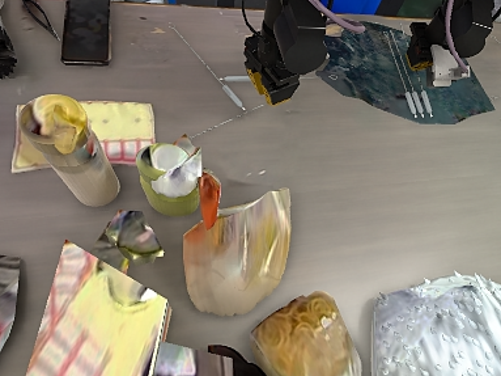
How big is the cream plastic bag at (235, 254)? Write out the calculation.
Physical size: about 16.0 cm
Edge pixels: (183, 261), (289, 247)
Size in pixels = sqrt((289 - 183)^2 + (261 - 247)^2) = 107 px
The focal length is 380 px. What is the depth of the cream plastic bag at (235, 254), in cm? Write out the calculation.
Distance from the camera = focal length * physical size / size in pixels = 380 * 16.0 / 107 = 56.8 cm
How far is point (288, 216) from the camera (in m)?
0.603
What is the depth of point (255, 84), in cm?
64.7
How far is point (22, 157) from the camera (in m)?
0.579
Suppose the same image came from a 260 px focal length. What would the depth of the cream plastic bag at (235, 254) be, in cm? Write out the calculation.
Distance from the camera = focal length * physical size / size in pixels = 260 * 16.0 / 107 = 38.9 cm
